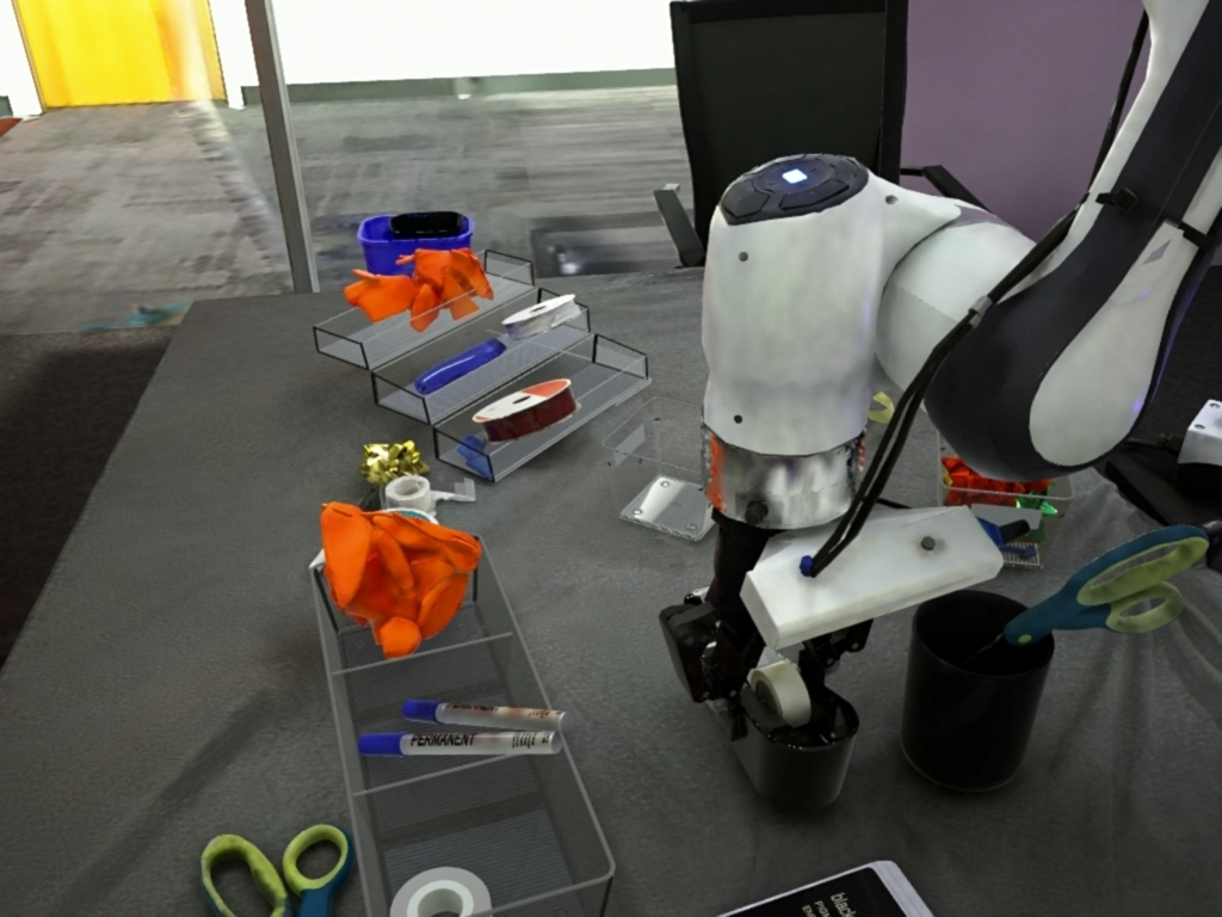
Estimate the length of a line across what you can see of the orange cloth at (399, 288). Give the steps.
True span ~ 13.7 cm
Edge pixels: (350, 304), (480, 263)
Span in pixels = sqrt((480 - 350)**2 + (304 - 263)**2) = 136 px
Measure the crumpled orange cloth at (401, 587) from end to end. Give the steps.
True span ~ 10.8 cm
Edge pixels: (324, 567), (461, 604)
Span in pixels = sqrt((461 - 324)**2 + (604 - 567)**2) = 142 px
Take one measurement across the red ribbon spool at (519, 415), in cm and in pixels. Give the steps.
True span ~ 9.0 cm
Edge pixels: (483, 430), (572, 394)
Span in pixels = sqrt((572 - 483)**2 + (430 - 394)**2) = 96 px
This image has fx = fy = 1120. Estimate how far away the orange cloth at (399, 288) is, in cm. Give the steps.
Distance = focal length * true span / span in pixels = 1120 * 13.7 / 136 = 112.8 cm
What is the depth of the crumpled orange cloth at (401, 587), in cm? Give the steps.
Distance = focal length * true span / span in pixels = 1120 * 10.8 / 142 = 85.2 cm
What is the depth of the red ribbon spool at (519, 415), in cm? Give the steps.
Distance = focal length * true span / span in pixels = 1120 * 9.0 / 96 = 105.0 cm
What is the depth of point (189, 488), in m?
1.037
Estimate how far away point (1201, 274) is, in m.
0.486
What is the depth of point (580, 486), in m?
1.028
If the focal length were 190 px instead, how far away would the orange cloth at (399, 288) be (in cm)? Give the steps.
Distance = focal length * true span / span in pixels = 190 * 13.7 / 136 = 19.1 cm
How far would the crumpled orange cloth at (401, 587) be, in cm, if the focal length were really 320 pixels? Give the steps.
Distance = focal length * true span / span in pixels = 320 * 10.8 / 142 = 24.3 cm
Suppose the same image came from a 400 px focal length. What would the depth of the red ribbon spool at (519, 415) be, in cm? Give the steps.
Distance = focal length * true span / span in pixels = 400 * 9.0 / 96 = 37.5 cm
